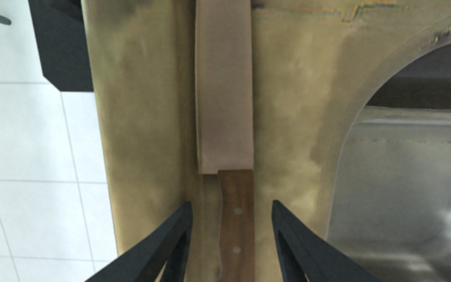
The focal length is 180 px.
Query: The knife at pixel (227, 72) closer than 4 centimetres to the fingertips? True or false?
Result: false
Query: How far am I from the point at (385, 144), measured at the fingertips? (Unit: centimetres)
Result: 30.3 centimetres
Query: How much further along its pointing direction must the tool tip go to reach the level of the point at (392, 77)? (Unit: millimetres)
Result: 172 millimetres
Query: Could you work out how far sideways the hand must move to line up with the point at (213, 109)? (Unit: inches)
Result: left: 0.4 inches
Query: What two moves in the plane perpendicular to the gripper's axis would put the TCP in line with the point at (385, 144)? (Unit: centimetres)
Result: right: 24.0 centimetres, down: 4.3 centimetres
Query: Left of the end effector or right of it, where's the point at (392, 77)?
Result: right
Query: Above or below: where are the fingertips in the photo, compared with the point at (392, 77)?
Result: below
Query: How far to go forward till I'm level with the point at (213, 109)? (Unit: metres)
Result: 0.019 metres
